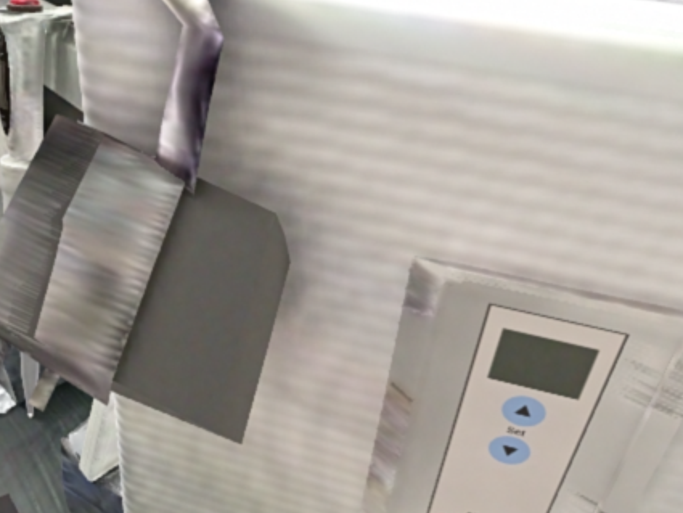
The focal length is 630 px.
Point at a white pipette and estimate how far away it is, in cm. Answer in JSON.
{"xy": [20, 42], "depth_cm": 42.0}
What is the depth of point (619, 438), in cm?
21.0
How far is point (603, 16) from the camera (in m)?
0.162
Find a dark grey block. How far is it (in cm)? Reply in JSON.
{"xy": [201, 267], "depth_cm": 16.3}
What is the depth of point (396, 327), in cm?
21.3
